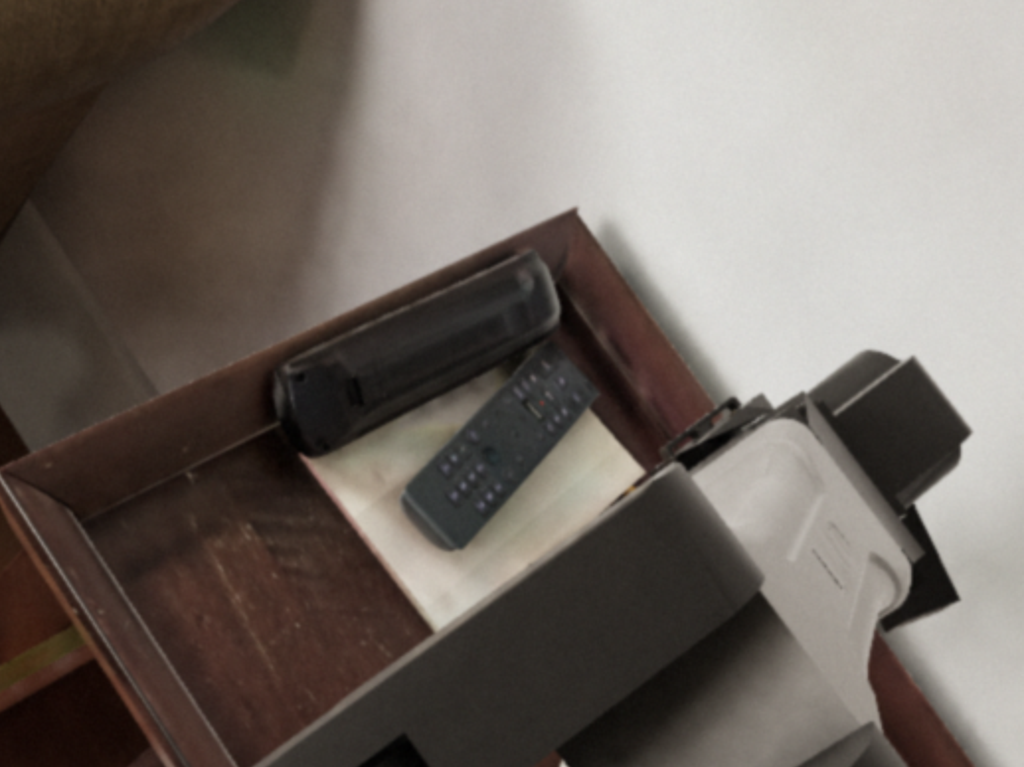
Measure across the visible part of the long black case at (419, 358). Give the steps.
Real span ~ 5.1 cm
Edge pixels: (395, 310), (439, 397)
Span in pixels = sqrt((439 - 395)**2 + (397 - 310)**2) = 97 px
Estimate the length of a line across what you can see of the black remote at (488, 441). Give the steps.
Real span ~ 4.3 cm
Edge pixels: (467, 421), (527, 476)
Span in pixels = sqrt((527 - 467)**2 + (476 - 421)**2) = 81 px
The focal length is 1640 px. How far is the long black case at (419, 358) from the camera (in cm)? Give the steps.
Depth = focal length * real span / span in pixels = 1640 * 5.1 / 97 = 86.2 cm
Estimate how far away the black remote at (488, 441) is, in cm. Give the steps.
Depth = focal length * real span / span in pixels = 1640 * 4.3 / 81 = 87.1 cm
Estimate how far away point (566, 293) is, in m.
0.967
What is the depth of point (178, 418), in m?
0.751
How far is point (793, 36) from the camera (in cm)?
89.2
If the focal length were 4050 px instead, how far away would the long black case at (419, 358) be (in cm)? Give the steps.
Depth = focal length * real span / span in pixels = 4050 * 5.1 / 97 = 212.9 cm
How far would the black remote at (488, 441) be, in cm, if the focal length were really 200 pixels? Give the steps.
Depth = focal length * real span / span in pixels = 200 * 4.3 / 81 = 10.6 cm
